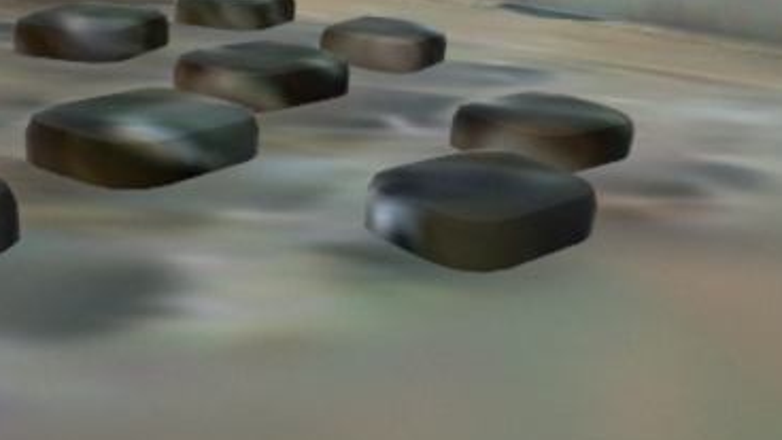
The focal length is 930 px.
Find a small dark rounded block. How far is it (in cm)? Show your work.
Pixel: (166, 141)
Opposite edges: (26, 138), (259, 138)
Apparent size = 259 − 26 = 233 px
Physical size ≈ 3.4 cm
Depth = focal length × physical size / apparent size = 930 × 3.4 / 233 = 13.6 cm
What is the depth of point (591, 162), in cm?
16.0
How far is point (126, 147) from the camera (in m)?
0.130
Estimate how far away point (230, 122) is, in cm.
14.3
